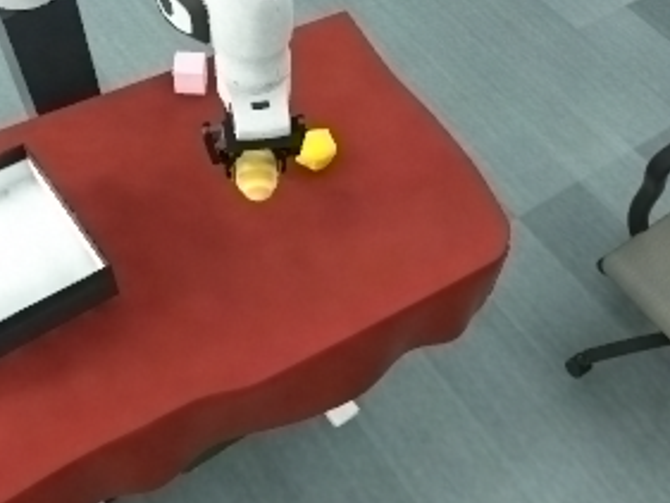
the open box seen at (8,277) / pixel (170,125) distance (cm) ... 37.6
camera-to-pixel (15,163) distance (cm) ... 106.1
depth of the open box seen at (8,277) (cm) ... 100.3
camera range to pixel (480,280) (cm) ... 114.7
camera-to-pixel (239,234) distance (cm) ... 112.3
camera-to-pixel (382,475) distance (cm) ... 169.7
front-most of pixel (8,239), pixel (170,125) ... pixel (8,239)
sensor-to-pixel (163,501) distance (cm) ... 162.8
